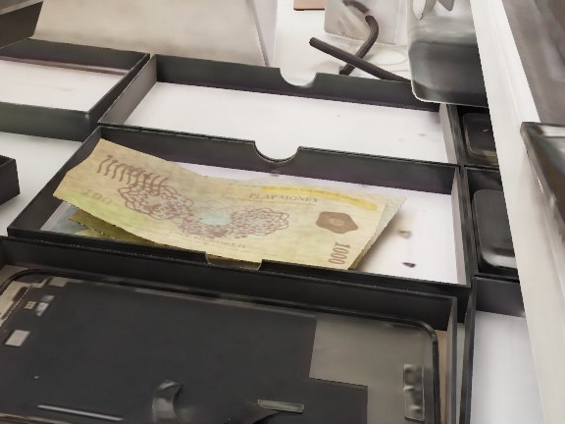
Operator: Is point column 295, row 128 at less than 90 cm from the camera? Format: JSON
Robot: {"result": true}
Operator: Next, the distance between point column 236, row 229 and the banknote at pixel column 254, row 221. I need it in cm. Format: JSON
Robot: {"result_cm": 0.9}
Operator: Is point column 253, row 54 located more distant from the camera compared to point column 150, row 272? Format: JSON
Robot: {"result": true}
